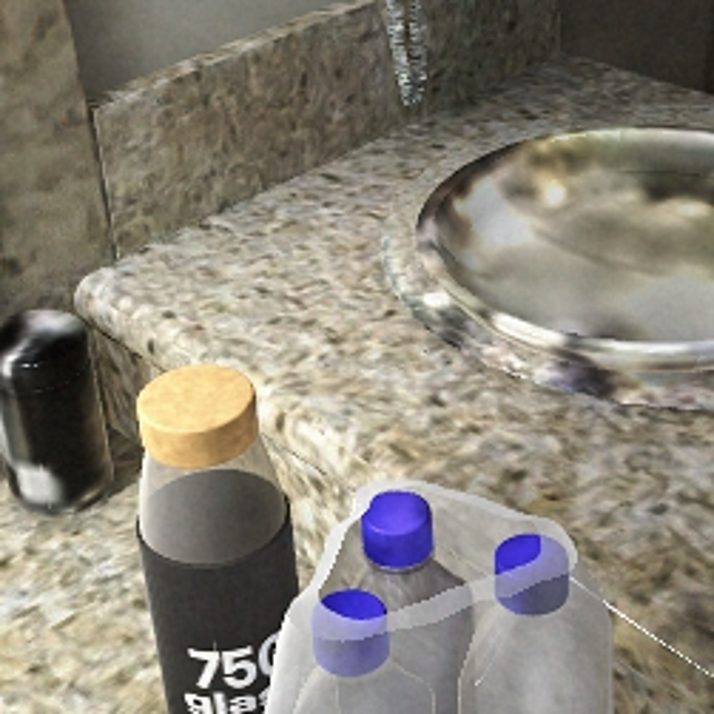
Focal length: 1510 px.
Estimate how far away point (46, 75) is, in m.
0.910
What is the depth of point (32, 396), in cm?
90.6
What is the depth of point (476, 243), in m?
0.945
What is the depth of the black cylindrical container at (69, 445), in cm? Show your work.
True span ~ 13.2 cm
Edges: (25, 310), (71, 514)
Apparent span = sqrt((71 - 25)**2 + (514 - 310)**2) = 209 px
Depth = focal length * true span / apparent span = 1510 * 13.2 / 209 = 95.4 cm
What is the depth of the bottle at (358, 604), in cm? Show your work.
True span ~ 2.5 cm
Edges: (322, 604), (384, 604)
Apparent span = 384 - 322 = 62 px
Depth = focal length * true span / apparent span = 1510 * 2.5 / 62 = 60.9 cm
